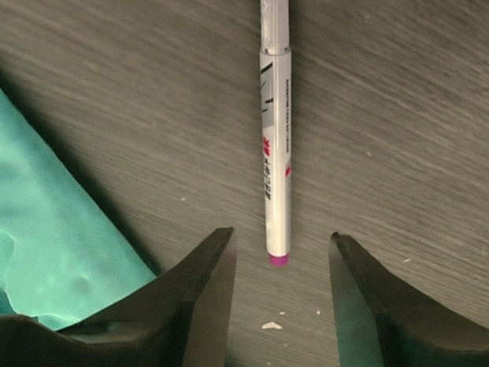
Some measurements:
Relative to the jaws, the side-to-side position of the surface at (98, 298) is 7.4 centimeters to the left.
The fingertips would come level with the surface at (98, 298) after a forward move of 0.6 centimeters.
